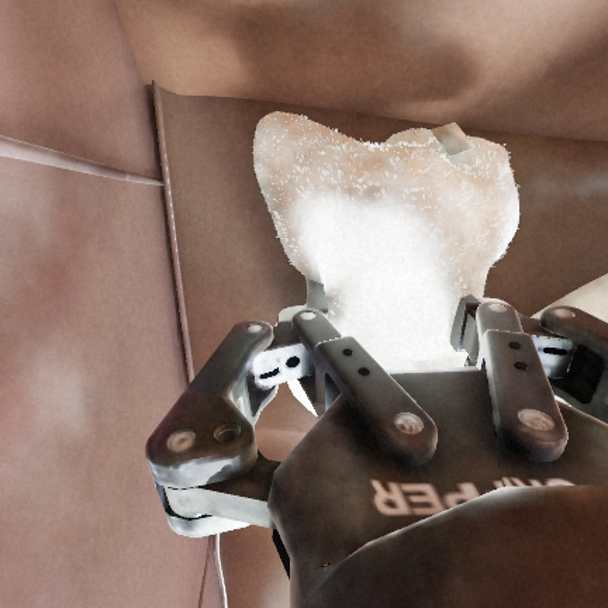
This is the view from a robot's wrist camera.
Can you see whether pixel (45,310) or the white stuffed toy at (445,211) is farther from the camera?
the white stuffed toy at (445,211)
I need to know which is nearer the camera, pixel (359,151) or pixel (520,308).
pixel (359,151)
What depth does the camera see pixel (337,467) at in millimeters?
73mm
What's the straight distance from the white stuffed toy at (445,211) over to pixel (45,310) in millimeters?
118mm
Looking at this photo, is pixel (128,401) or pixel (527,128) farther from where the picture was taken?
pixel (527,128)
